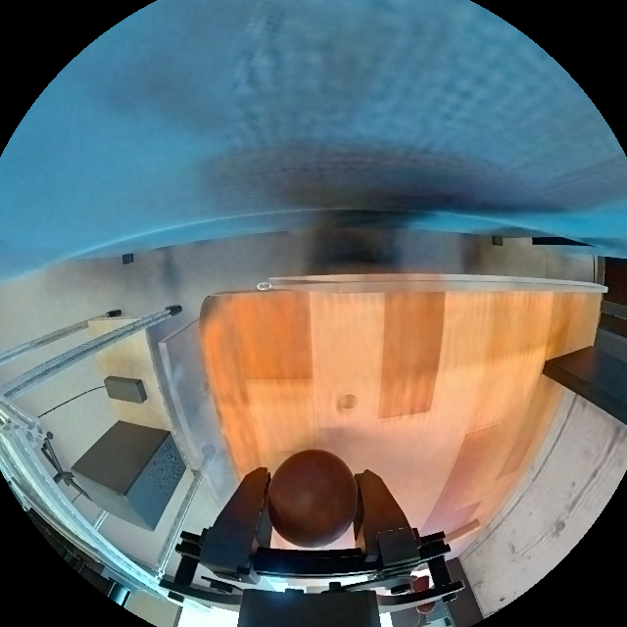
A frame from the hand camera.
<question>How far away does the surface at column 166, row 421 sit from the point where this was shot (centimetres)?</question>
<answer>53.1 centimetres</answer>
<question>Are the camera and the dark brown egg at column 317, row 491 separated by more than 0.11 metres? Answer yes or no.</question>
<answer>no</answer>
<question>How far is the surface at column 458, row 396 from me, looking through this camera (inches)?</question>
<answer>4.2 inches</answer>
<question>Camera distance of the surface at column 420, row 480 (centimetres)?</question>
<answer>12.0 centimetres</answer>
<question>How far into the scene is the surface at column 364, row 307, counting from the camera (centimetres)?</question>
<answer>9.6 centimetres</answer>
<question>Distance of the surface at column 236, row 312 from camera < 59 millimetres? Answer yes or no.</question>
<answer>no</answer>
